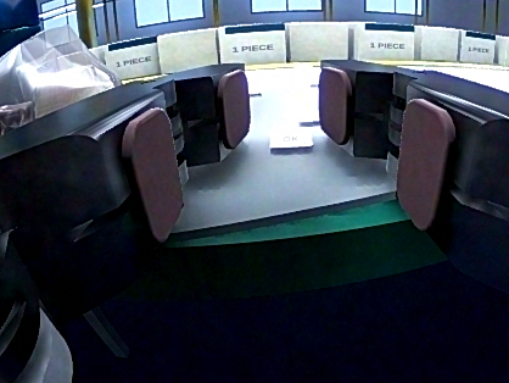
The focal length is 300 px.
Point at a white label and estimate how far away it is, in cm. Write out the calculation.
Position in the image: (286, 137)
Edges: (270, 139), (311, 139)
Size in the image = 311 - 270 = 41 px
Actual size ≈ 2.1 cm
Distance = focal length · actual size / size in the image = 300 · 2.1 / 41 = 15.4 cm
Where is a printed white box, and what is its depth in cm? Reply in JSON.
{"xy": [136, 64], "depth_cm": 44.1}
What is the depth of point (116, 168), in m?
0.052
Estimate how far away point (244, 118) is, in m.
0.131
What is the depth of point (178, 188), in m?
0.077
